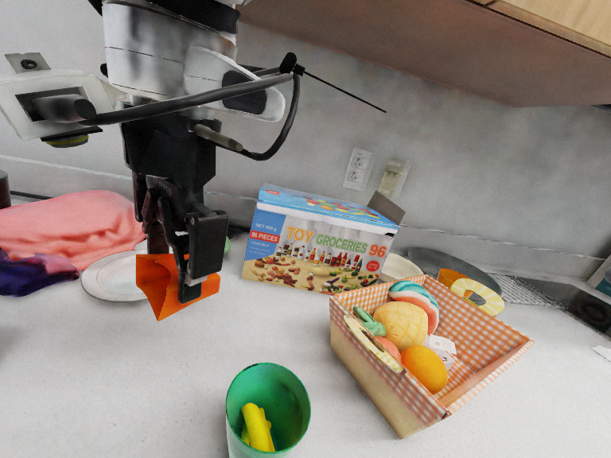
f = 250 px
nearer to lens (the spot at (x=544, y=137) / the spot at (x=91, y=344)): spot at (x=91, y=344)
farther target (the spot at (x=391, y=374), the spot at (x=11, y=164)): spot at (x=11, y=164)
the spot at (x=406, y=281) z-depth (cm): 44.8
